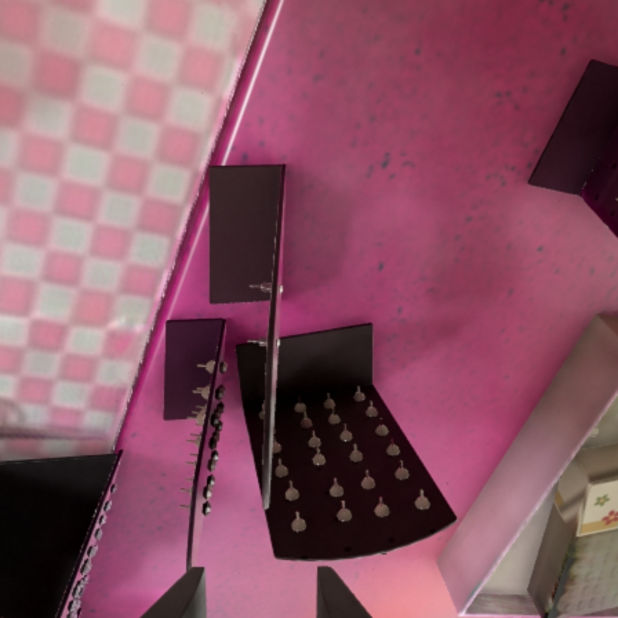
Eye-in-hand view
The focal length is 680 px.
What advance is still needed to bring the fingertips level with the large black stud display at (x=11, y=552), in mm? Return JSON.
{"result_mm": 167}
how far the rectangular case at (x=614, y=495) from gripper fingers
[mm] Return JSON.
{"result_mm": 251}
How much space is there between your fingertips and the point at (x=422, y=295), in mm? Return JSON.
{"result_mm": 174}
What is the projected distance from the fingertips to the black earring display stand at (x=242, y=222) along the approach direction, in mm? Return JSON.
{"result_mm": 128}
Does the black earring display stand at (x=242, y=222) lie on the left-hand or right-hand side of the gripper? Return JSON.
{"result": "left"}
